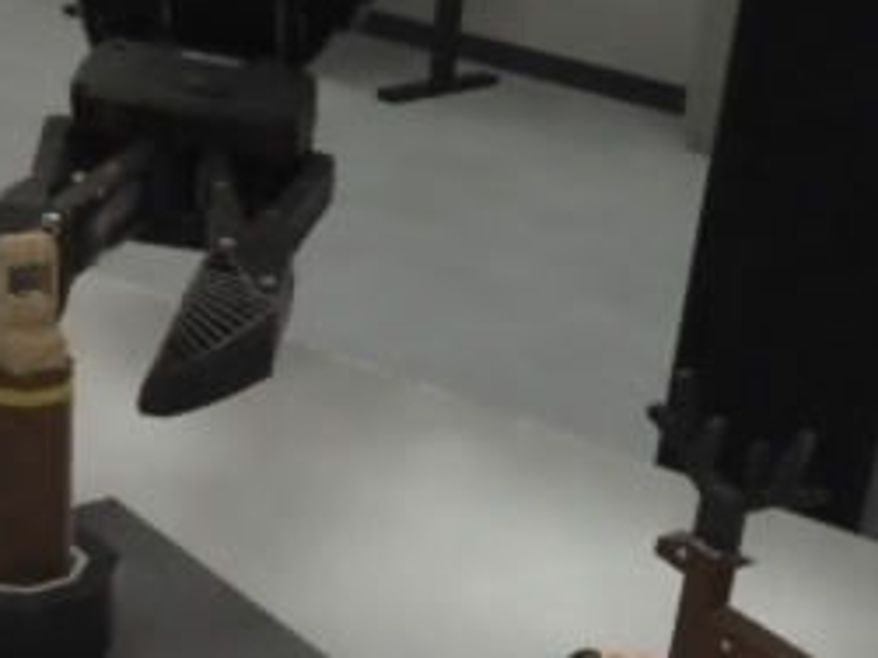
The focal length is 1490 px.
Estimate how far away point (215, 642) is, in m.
0.41
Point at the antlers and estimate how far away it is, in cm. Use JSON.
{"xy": [729, 523], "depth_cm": 39.5}
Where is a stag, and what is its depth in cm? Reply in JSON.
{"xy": [701, 649], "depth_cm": 40.8}
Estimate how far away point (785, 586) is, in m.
0.54
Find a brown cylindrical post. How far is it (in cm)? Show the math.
Location: (33, 369)
Edge pixels: (22, 235), (22, 587)
Size in pixels = 587 - 235 = 352 px
True size ~ 9.1 cm
Distance = focal length * true size / size in pixels = 1490 * 9.1 / 352 = 38.5 cm
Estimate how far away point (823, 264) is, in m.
0.92
